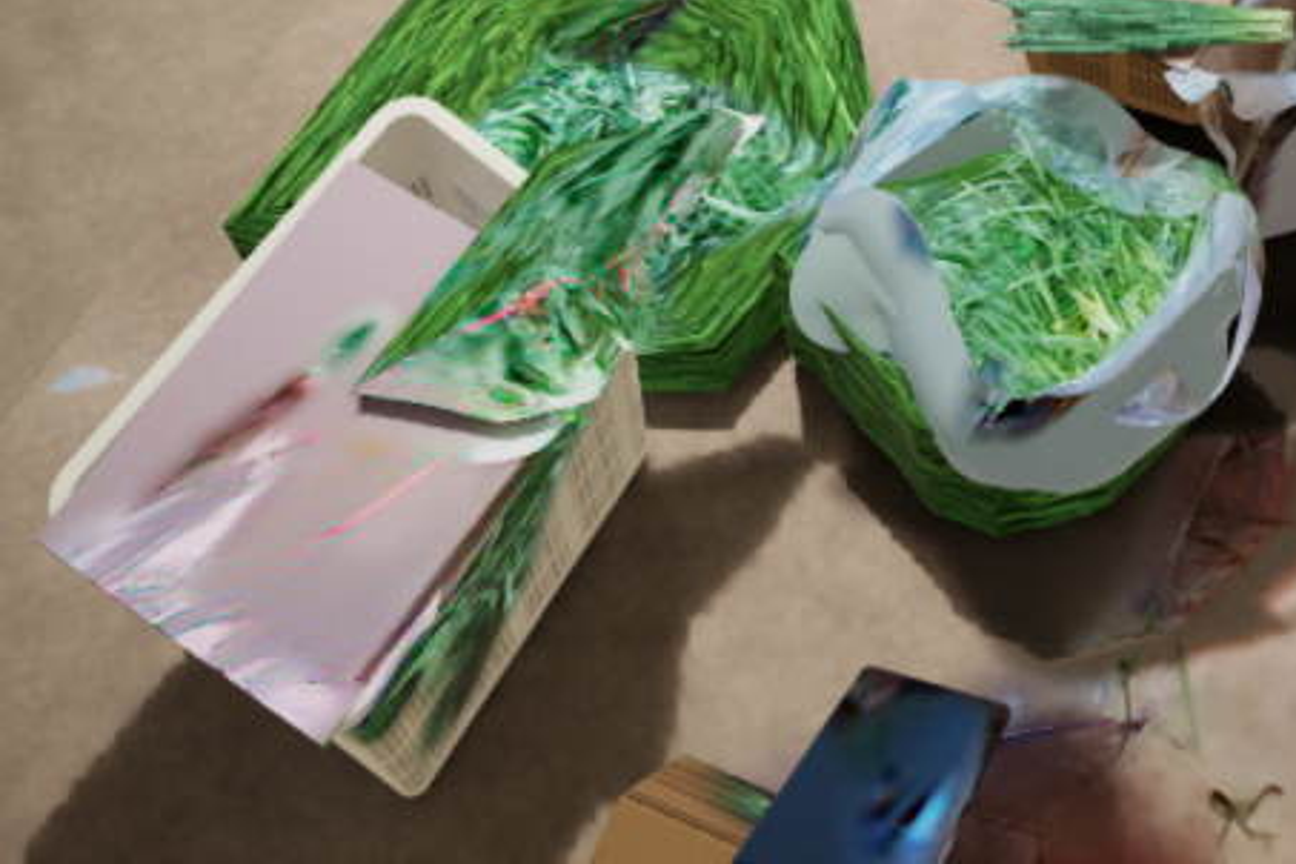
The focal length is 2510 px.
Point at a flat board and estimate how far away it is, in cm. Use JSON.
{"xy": [298, 476], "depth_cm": 287.6}
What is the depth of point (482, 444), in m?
2.880
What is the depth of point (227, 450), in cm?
290.1
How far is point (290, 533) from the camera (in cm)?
283.7
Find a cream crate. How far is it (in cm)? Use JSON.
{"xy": [573, 493], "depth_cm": 311.8}
